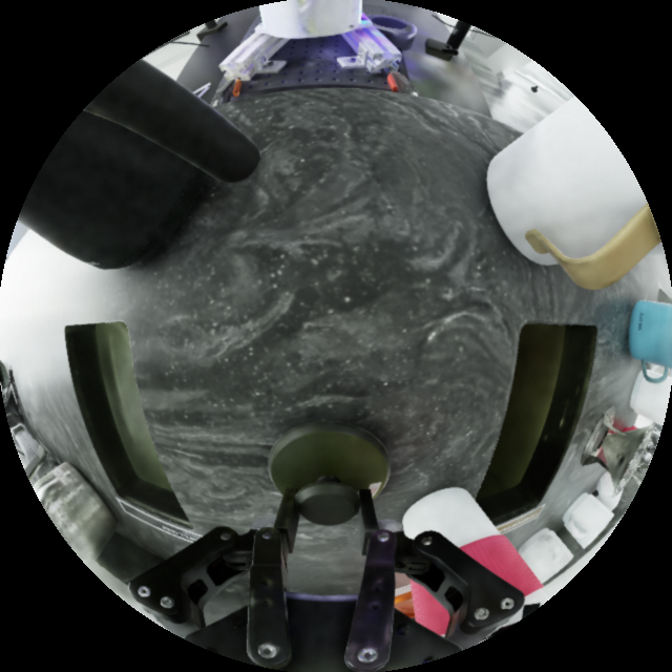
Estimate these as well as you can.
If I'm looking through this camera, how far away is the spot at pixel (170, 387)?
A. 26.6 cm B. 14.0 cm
B

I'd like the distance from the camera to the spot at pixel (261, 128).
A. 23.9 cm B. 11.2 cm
B

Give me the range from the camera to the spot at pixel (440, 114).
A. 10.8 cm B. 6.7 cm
A

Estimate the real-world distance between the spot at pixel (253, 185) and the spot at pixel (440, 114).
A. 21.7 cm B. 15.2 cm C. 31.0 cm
B

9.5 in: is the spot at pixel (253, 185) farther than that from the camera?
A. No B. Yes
A

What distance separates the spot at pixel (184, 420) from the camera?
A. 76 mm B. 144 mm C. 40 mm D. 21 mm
B

